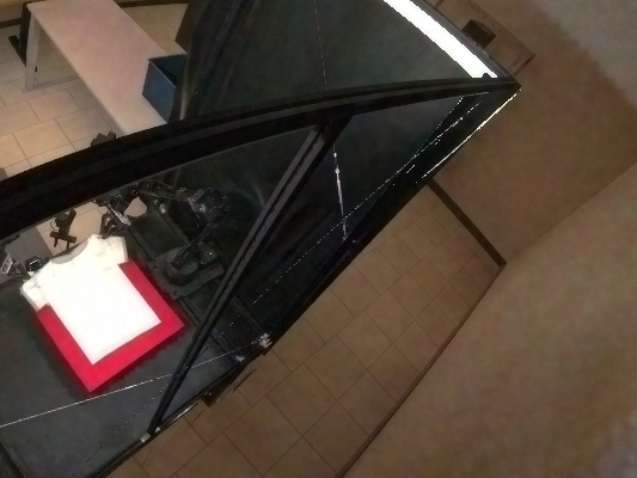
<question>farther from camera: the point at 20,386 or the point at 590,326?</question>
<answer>the point at 590,326</answer>
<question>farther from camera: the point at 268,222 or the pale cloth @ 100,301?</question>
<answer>the pale cloth @ 100,301</answer>
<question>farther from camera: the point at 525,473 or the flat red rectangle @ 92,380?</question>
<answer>the flat red rectangle @ 92,380</answer>
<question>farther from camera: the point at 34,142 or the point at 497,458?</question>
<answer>the point at 34,142</answer>
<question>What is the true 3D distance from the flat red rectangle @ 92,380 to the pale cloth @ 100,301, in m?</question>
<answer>~0.28 m</answer>
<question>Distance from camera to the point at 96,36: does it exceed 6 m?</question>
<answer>no</answer>
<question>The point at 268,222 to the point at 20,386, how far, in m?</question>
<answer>~1.19 m</answer>
